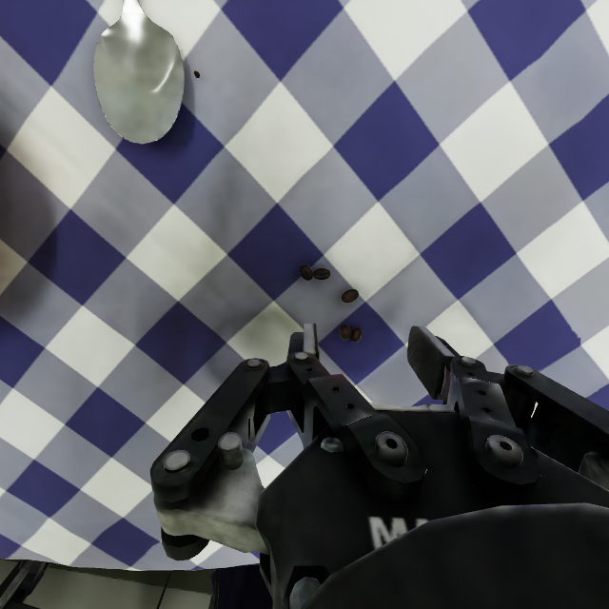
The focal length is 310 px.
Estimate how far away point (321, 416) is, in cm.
9.9
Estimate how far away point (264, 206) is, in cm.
17.4
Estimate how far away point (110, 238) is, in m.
0.179
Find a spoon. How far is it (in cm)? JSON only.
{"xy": [122, 84], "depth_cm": 14.9}
